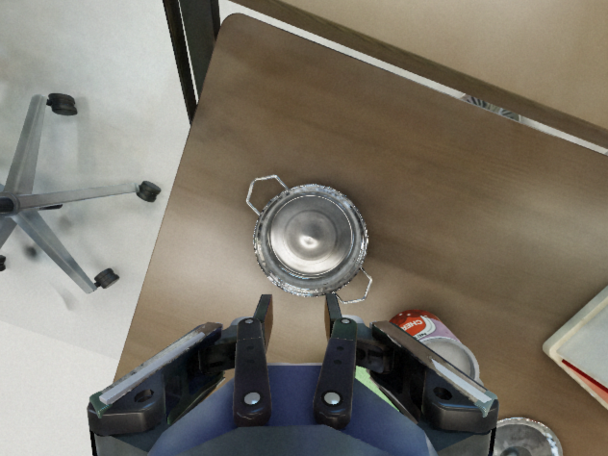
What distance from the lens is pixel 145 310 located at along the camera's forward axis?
11.15 inches

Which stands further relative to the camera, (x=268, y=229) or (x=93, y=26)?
(x=93, y=26)

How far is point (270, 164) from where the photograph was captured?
0.260 m

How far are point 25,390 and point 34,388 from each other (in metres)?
0.039

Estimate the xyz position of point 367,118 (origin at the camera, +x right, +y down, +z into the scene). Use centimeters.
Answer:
(5.8, -10.1, 25.2)

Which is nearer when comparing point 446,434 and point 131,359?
point 446,434

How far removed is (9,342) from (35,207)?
0.671m

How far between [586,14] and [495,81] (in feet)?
0.154

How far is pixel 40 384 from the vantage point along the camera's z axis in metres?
1.107

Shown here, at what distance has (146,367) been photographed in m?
0.104

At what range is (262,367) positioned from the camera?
10.0 centimetres

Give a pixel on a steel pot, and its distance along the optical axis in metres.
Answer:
[332, 236], 0.266 metres

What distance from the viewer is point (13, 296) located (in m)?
1.051

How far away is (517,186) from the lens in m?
0.256

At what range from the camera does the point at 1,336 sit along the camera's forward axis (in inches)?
42.47

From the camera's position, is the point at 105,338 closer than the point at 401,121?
No

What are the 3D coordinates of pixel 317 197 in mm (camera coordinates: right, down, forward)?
(13, -29, 261)

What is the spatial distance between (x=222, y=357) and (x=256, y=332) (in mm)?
21
